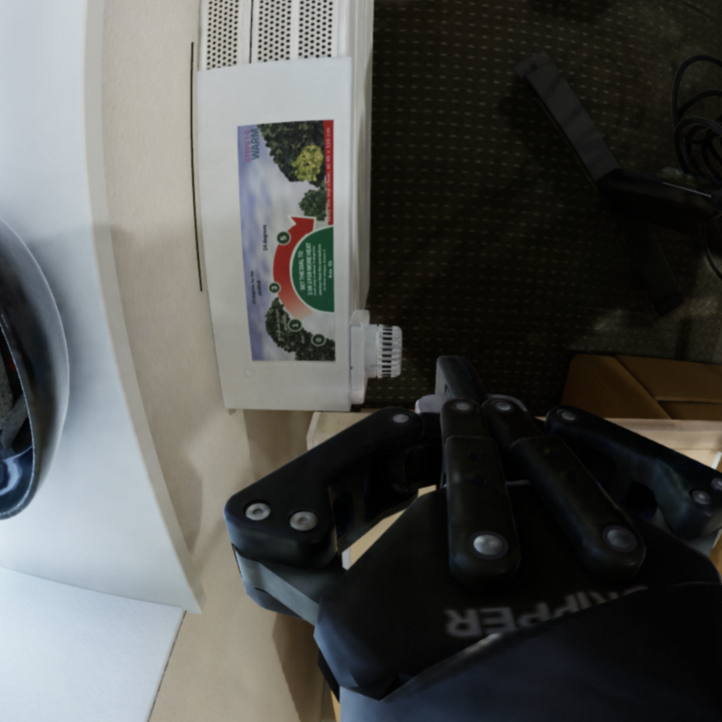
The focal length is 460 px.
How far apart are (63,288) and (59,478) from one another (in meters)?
0.136

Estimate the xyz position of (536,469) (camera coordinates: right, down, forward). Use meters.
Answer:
(0.038, 0.023, 0.091)

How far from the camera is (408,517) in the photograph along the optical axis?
0.287ft

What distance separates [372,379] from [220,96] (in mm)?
821

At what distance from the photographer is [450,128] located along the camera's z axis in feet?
2.756

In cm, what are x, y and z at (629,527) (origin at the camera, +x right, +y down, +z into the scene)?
(5.0, 3.0, 7.1)

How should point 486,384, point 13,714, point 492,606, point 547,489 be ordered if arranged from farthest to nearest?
point 486,384, point 13,714, point 547,489, point 492,606

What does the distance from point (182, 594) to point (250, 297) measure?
0.245 m

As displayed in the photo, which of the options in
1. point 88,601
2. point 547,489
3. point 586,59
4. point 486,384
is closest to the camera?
point 547,489

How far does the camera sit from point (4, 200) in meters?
0.183

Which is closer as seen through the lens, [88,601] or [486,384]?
[88,601]

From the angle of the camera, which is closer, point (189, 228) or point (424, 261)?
point (189, 228)

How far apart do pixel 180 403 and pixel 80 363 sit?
11.3 cm

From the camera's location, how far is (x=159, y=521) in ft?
0.867

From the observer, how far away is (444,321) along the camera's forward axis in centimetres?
101.2

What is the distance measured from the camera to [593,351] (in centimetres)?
102.0

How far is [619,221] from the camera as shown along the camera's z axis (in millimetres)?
824

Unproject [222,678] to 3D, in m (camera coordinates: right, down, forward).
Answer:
(-0.141, 0.303, 0.356)

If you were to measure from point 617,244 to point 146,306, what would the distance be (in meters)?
0.986

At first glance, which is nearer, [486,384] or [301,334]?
[301,334]

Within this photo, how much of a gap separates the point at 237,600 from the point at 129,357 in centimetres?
32.2

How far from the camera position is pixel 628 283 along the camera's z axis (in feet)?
3.097

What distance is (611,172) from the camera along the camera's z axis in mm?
767
